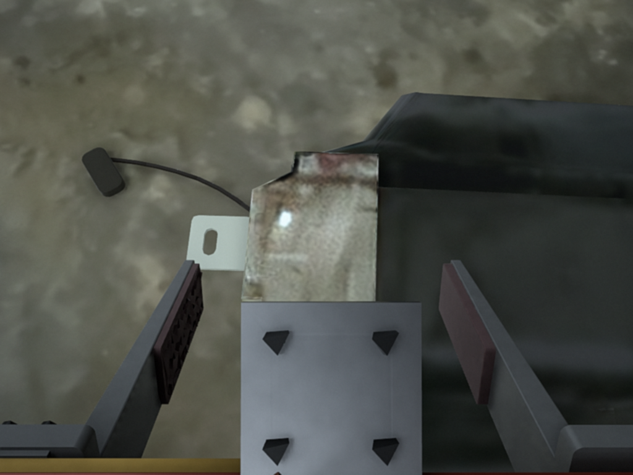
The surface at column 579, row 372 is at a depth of 9.2 in.
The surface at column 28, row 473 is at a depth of 3.7 in.
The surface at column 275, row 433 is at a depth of 3.2 in.
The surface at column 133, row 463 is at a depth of 4.0 in.
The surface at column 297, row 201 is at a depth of 9.9 in.
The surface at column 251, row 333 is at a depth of 3.2 in.
